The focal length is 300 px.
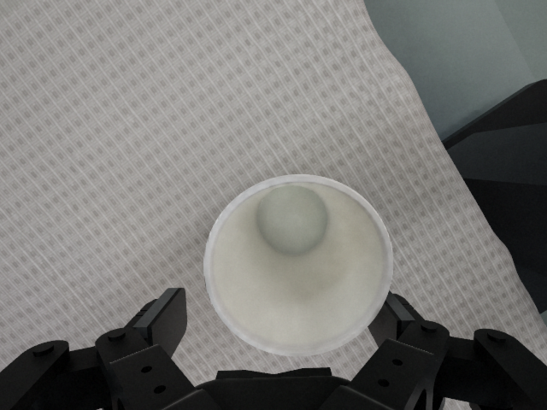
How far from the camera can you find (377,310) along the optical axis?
0.118m

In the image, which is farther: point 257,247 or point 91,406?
point 257,247

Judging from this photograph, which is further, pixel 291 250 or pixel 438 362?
pixel 291 250

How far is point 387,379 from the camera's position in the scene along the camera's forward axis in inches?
2.67

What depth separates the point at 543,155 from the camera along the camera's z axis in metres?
0.324

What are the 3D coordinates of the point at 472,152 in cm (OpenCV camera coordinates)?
(31.8, -8.3, 46.9)

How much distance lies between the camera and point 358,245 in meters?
0.149

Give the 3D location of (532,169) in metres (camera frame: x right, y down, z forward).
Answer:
(0.278, -0.038, 0.311)

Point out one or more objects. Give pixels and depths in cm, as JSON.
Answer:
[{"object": "white cup", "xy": [305, 277], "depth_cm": 18.3}]

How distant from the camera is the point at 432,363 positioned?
7.6 cm

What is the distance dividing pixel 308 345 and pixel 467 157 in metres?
0.464

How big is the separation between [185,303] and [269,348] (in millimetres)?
46

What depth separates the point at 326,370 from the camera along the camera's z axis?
82 millimetres

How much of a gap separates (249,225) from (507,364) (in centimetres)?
13.9

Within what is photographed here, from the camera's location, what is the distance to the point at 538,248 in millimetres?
335

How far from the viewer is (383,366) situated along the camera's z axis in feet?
0.238

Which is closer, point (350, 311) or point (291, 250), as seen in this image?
point (350, 311)

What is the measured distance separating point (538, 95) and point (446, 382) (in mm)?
944
